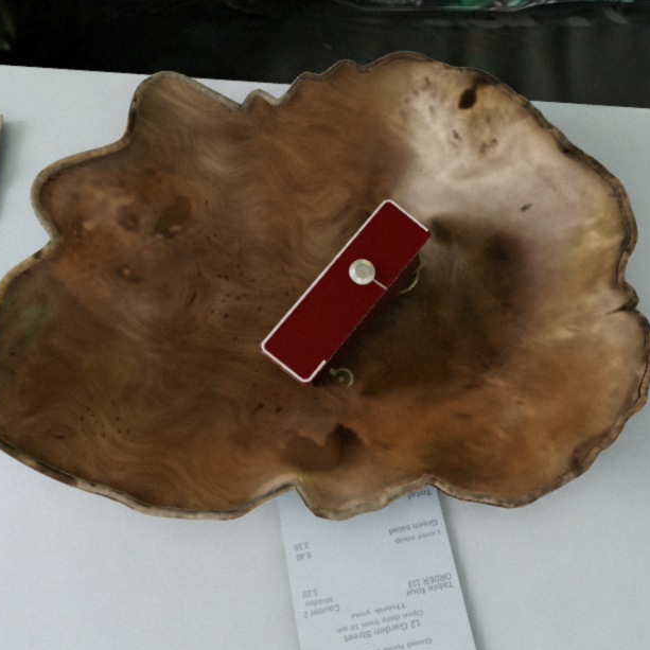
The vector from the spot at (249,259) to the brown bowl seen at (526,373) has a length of 16 cm.
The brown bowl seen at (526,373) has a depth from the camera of 28 cm.
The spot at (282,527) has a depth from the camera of 29 cm.
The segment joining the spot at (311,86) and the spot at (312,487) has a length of 22 cm.
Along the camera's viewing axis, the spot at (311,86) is 33 cm out.
